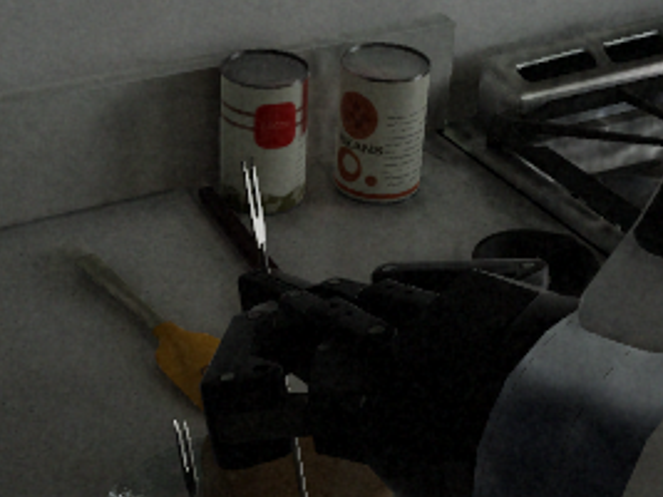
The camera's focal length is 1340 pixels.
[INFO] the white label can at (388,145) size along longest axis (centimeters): 13.4
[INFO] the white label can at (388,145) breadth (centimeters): 6.9
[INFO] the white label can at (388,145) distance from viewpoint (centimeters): 106.9
